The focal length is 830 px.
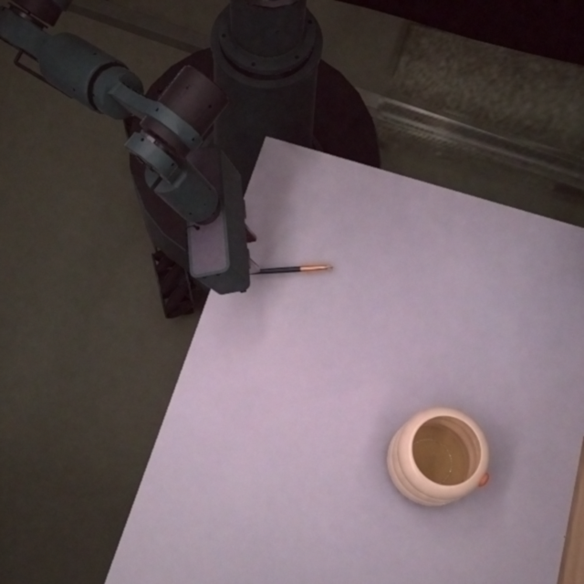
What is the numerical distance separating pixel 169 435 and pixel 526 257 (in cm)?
52.3

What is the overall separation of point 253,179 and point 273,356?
250 mm

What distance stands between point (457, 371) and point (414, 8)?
120.2cm

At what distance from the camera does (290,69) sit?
1.14 m

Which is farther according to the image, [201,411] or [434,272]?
[434,272]

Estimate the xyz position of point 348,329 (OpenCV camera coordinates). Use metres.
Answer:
(0.072, 0.049, 1.067)

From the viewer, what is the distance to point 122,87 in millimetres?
823

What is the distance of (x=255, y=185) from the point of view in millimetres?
1129

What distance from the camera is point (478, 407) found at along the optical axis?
1.04m

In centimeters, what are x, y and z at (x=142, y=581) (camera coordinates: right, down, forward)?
(-17.1, 33.2, 95.4)

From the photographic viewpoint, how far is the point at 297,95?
120.0 cm

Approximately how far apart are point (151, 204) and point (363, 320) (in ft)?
1.99

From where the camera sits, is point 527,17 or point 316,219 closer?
point 316,219

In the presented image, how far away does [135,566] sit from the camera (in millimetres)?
959

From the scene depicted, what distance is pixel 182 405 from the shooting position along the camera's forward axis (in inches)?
40.31

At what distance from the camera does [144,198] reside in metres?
1.53

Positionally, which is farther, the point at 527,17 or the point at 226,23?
the point at 527,17

